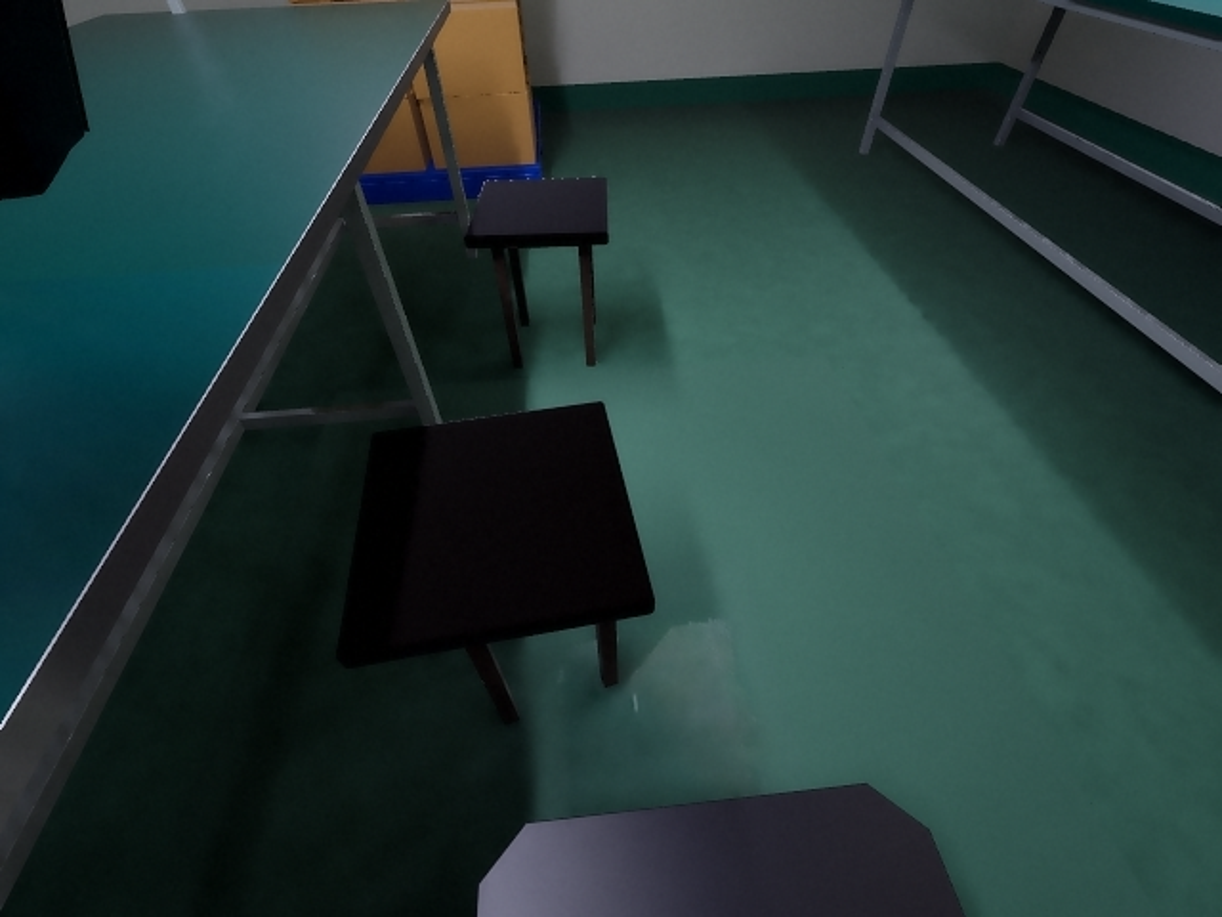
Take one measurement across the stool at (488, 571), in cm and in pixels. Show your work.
True size ≈ 37.7 cm
Edge pixels: (345, 591), (643, 550)
Size in pixels = √((643 − 345)² + (591 − 550)²) = 301 px
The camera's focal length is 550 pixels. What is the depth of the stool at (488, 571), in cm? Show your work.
Depth = focal length × true size ÷ size in pixels = 550 × 37.7 ÷ 301 = 68.9 cm
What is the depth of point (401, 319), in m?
1.227
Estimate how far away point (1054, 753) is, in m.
1.008
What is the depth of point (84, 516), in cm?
36.7
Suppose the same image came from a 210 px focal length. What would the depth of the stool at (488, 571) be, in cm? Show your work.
Depth = focal length × true size ÷ size in pixels = 210 × 37.7 ÷ 301 = 26.3 cm
